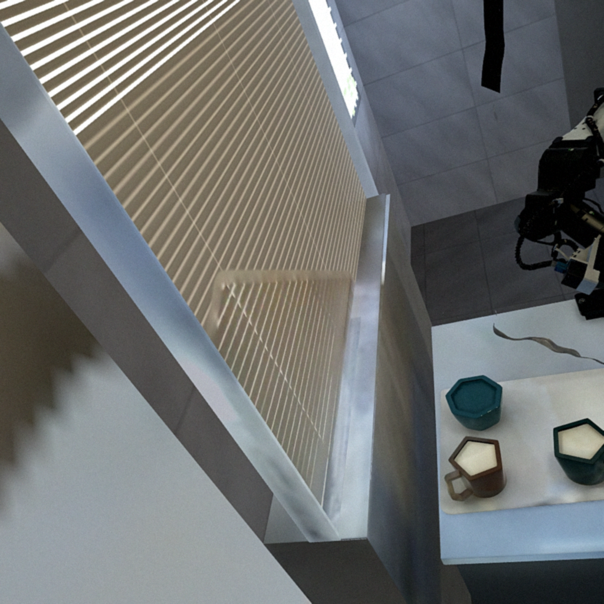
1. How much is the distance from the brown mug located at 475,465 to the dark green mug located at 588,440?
0.190 m
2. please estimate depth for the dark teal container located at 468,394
1.113 m
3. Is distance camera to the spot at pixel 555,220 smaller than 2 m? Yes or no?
Yes
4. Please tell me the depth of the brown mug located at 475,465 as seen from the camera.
0.966 m
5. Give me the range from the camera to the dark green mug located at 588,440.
0.916 m
